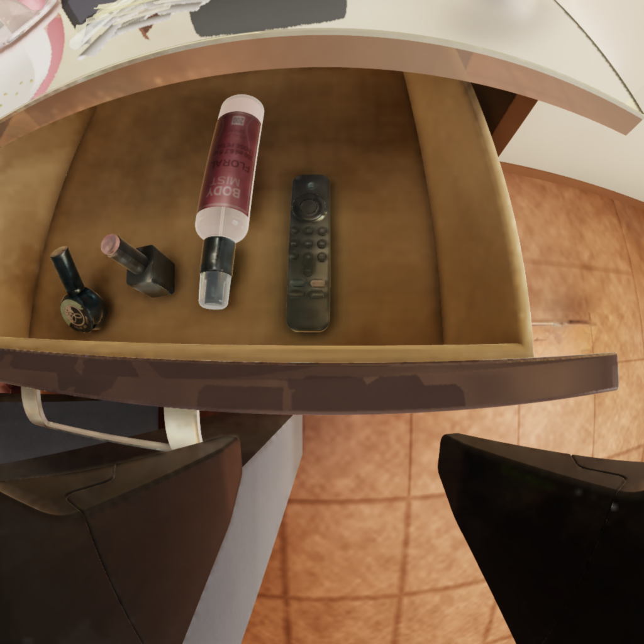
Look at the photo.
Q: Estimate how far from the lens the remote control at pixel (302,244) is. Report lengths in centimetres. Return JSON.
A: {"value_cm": 26.5}
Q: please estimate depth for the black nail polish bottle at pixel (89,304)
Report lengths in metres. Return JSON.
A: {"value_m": 0.243}
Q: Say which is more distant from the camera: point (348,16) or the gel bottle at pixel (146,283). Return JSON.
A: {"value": "gel bottle at pixel (146,283)"}
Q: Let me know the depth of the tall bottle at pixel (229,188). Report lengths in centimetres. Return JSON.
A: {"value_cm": 24.7}
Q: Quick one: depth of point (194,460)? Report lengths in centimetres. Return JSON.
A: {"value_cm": 5.0}
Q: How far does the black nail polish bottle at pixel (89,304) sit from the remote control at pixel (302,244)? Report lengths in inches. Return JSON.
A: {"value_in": 7.9}
